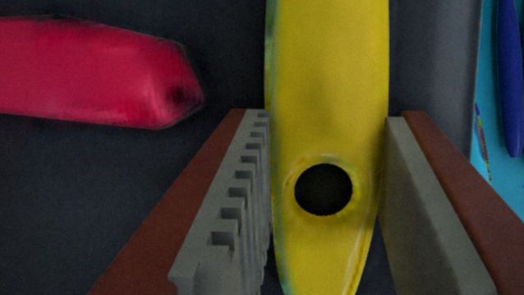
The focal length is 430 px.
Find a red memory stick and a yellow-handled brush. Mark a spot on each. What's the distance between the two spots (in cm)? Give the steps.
Red memory stick: pixel (126, 93), depth ~ 6.9 cm
Yellow-handled brush: pixel (313, 260), depth ~ 7.0 cm
Difference in the image plane ~ 4.0 cm
Depth difference = 7.0 - 6.9 = 0.1 cm
Total distance = sqrt(difference in the image plane**2 + depth difference**2) = sqrt(4.0**2 + 0.1**2) = 4.0 cm
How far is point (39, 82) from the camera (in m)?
0.070
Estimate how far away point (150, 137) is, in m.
0.077
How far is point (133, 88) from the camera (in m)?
0.069
